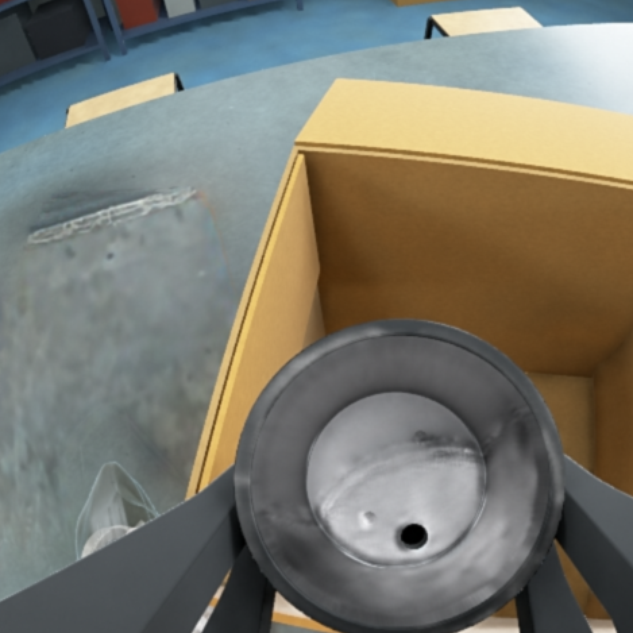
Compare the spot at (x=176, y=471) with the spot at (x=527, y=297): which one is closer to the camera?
The spot at (x=527, y=297).
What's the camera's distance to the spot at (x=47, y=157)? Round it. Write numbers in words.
Seventy centimetres.
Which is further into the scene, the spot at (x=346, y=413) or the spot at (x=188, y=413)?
The spot at (x=188, y=413).
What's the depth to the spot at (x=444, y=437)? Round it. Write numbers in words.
Nine centimetres.
